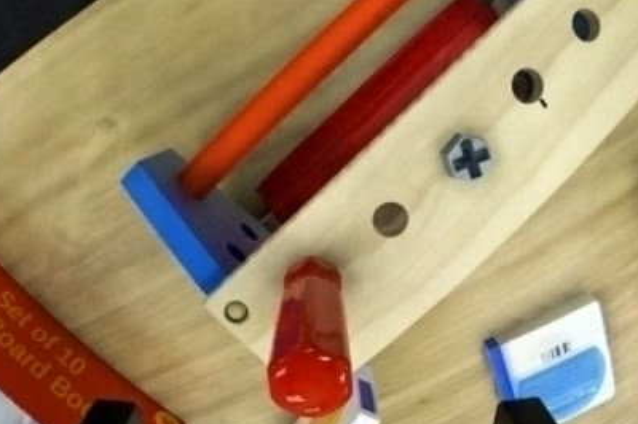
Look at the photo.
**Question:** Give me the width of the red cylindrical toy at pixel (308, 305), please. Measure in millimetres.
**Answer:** approximately 23 millimetres

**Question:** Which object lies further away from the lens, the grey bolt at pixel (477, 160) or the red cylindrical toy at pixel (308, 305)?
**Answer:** the grey bolt

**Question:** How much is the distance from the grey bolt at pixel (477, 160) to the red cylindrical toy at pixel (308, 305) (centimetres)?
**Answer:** approximately 9.0 centimetres

